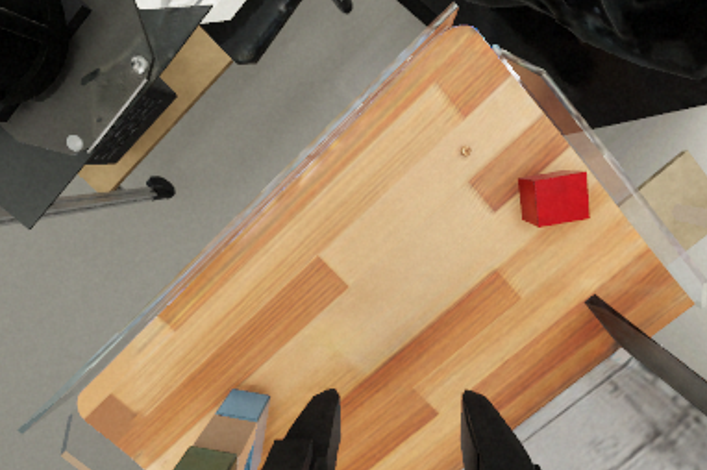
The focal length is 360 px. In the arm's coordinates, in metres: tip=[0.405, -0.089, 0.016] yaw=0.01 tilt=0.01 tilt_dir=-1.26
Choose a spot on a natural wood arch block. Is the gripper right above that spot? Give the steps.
Natural wood arch block: pixel (217, 428)
Spot straight below the gripper: (397, 315)
Error right in the picture ≈ -0.117 m
Error up in the picture ≈ -0.058 m
Picture right, in the arm's axes = (cos(yaw), sin(yaw)) = (cos(0.01), sin(0.01)) = (1.000, 0.010)
Picture up, in the arm's axes = (-sin(yaw), cos(yaw)) = (-0.010, 1.000)
Move = error right * picture right + error up * picture up = -0.117 * (1.000, 0.010) + (-0.058) * (-0.010, 1.000) = (-0.116, -0.059) m
New position = tip + move = (0.405, -0.089) + (-0.116, -0.059) = (0.289, -0.148) m
Distance to move = sqrt((-0.116)^2 + (-0.059)^2) = 0.130 m
Lined up (within 0.02 m)? 0.130 >= 0.02, so no
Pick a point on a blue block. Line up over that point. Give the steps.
Blue block: pixel (248, 408)
Spot straight below the gripper: (397, 315)
Error right in the picture ≈ -0.106 m
Error up in the picture ≈ -0.060 m
Picture right, in the arm's axes = (cos(yaw), sin(yaw)) = (cos(0.01), sin(0.01)) = (1.000, 0.010)
Picture up, in the arm's axes = (-sin(yaw), cos(yaw)) = (-0.010, 1.000)
Move = error right * picture right + error up * picture up = -0.106 * (1.000, 0.010) + (-0.060) * (-0.010, 1.000) = (-0.105, -0.061) m
New position = tip + move = (0.405, -0.089) + (-0.105, -0.061) = (0.300, -0.150) m
Distance to move = sqrt((-0.105)^2 + (-0.061)^2) = 0.121 m
Already lined up (within 0.02 m)? 0.121 >= 0.02, so no
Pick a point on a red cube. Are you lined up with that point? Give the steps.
Red cube: pixel (537, 193)
Spot straight below the gripper: (397, 315)
Error right in the picture ≈ 0.082 m
Error up in the picture ≈ 0.090 m
Picture right, in the arm's axes = (cos(yaw), sin(yaw)) = (cos(0.01), sin(0.01)) = (1.000, 0.010)
Picture up, in the arm's axes = (-sin(yaw), cos(yaw)) = (-0.010, 1.000)
Move = error right * picture right + error up * picture up = 0.082 * (1.000, 0.010) + 0.090 * (-0.010, 1.000) = (0.081, 0.091) m
New position = tip + move = (0.405, -0.089) + (0.081, 0.091) = (0.486, 0.002) m
Distance to move = sqrt(0.081^2 + 0.091^2) = 0.122 m
Lined up (within 0.02 m)? 0.122 >= 0.02, so no
